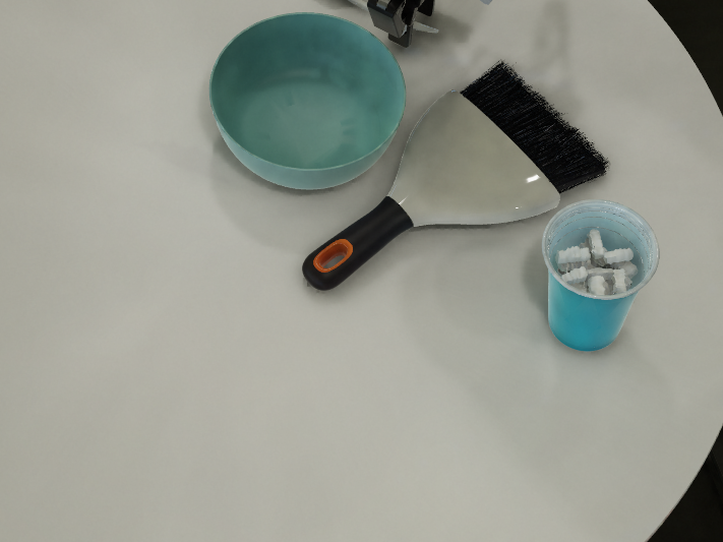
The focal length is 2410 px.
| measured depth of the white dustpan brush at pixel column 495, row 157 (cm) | 211 |
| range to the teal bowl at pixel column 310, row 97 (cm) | 217 |
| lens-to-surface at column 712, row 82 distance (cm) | 314 |
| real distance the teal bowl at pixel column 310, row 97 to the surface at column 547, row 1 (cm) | 25 |
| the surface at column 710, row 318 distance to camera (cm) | 208 |
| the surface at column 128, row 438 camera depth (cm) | 199 |
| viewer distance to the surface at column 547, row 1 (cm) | 225 |
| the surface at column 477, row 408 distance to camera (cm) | 202 |
